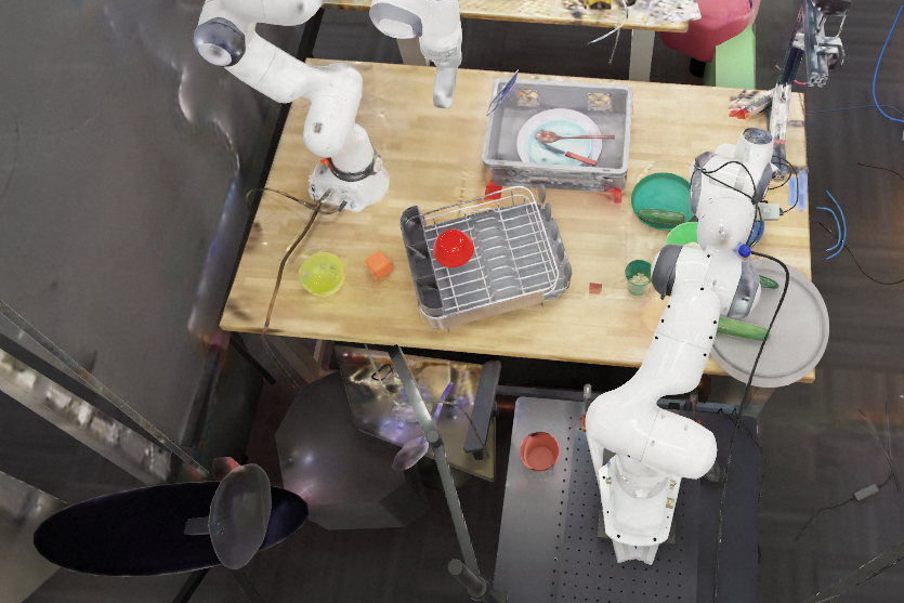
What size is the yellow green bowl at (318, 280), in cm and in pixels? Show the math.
True size ≈ 11.5 cm
Opposite edges: (298, 273), (344, 273)
Size in pixels = 344 − 298 = 46 px
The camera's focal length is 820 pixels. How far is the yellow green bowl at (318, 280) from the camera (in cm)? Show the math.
Distance = focal length × true size ÷ size in pixels = 820 × 11.5 ÷ 46 = 205.0 cm
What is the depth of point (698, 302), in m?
1.515
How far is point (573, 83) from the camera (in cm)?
231.6
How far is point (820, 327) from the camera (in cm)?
209.6
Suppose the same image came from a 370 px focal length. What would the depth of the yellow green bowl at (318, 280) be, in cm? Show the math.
Distance = focal length × true size ÷ size in pixels = 370 × 11.5 ÷ 46 = 92.5 cm
